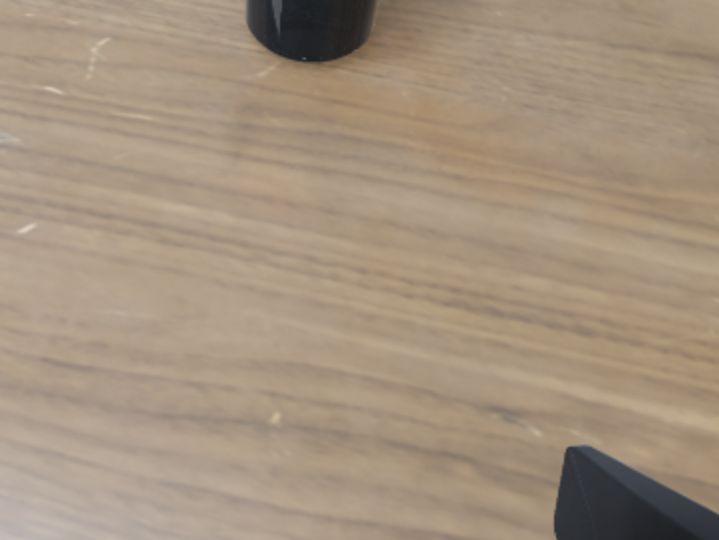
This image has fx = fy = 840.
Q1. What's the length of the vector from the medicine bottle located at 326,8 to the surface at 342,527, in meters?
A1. 0.152

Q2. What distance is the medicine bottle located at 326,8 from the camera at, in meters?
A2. 0.259

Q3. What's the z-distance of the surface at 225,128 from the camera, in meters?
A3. 0.270

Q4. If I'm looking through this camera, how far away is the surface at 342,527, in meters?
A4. 0.219

